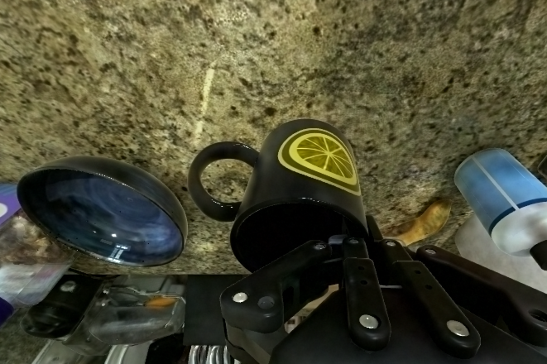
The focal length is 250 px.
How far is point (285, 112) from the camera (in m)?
0.280
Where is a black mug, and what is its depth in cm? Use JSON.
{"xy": [301, 172], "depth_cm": 13.5}
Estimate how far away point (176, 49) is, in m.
0.240
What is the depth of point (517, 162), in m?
0.280
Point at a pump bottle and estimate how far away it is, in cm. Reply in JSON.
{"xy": [507, 203], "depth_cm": 24.8}
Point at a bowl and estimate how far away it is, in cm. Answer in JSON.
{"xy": [103, 190], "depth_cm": 35.6}
